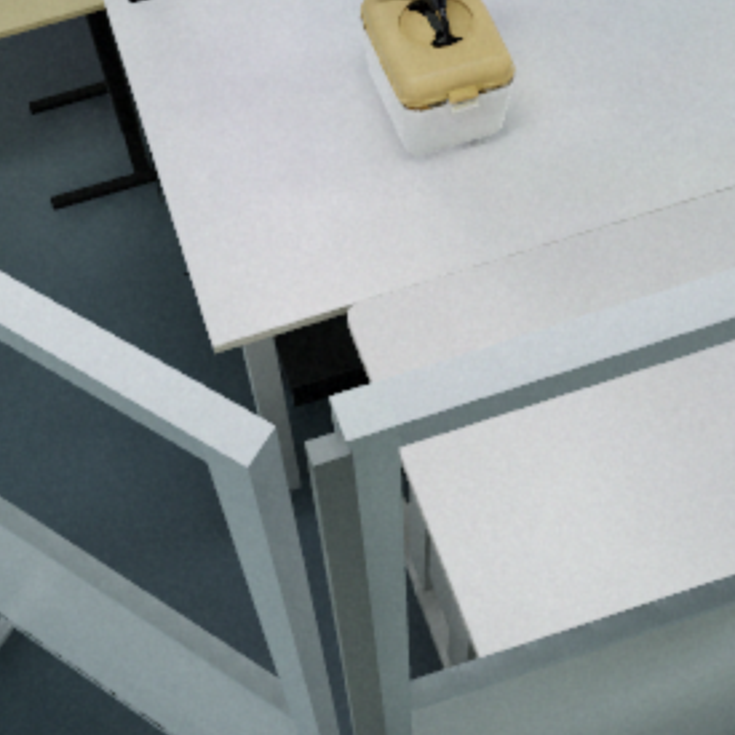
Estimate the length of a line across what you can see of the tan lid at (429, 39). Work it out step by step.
True span ≈ 18.6 cm
Opposite edges: (382, 64), (488, 10)
Span in pixels = √((488 − 382)² + (64 − 10)²) = 119 px
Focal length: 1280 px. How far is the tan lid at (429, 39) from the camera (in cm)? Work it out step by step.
Distance = focal length × true span / span in pixels = 1280 × 18.6 / 119 = 200.1 cm
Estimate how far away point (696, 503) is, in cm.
172.3
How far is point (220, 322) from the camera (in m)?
1.962
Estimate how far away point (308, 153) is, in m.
2.117
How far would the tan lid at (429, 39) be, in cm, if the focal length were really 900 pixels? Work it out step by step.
Distance = focal length × true span / span in pixels = 900 × 18.6 / 119 = 140.7 cm
